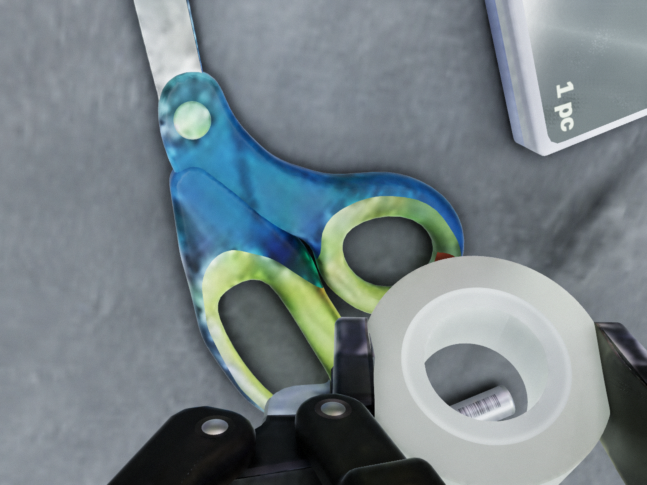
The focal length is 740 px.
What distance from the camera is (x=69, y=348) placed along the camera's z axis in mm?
223

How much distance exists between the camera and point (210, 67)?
0.20m

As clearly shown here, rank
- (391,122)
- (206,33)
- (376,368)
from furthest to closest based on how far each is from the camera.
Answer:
(391,122), (206,33), (376,368)

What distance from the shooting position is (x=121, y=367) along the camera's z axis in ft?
0.75

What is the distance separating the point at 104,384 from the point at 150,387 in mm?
14

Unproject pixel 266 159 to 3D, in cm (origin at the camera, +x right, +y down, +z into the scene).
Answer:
(-1.6, -2.3, 20.6)

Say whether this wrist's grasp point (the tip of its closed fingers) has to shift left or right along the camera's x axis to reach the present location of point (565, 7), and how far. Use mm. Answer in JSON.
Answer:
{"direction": "right", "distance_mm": 33}

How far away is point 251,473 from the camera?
0.368 feet

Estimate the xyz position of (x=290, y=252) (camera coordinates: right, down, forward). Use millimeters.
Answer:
(-9, 3, 216)

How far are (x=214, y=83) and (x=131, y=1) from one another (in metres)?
0.03

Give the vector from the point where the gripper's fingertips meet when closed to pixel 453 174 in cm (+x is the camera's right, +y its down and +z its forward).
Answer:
(0.7, -4.7, 6.7)

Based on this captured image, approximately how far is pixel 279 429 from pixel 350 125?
0.12 meters

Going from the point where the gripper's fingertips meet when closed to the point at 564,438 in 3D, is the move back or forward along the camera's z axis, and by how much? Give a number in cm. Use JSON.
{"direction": "back", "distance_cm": 2.1}

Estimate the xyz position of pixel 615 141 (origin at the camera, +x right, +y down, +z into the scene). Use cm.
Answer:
(9.6, -3.3, 24.4)

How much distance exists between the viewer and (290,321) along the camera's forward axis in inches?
9.39

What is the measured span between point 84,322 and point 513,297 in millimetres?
127

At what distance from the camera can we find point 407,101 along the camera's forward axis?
22.2 cm

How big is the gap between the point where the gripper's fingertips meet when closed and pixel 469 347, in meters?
0.10

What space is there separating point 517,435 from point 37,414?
0.15 metres

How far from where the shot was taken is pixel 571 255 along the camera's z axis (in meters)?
0.26

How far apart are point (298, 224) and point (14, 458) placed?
0.383 ft

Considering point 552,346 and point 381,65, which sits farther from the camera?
point 381,65

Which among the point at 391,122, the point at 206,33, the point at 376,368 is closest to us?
the point at 376,368

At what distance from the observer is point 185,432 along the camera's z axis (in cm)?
11.2

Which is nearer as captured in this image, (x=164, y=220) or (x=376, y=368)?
(x=376, y=368)

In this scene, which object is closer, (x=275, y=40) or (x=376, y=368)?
(x=376, y=368)

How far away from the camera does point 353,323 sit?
0.16 metres
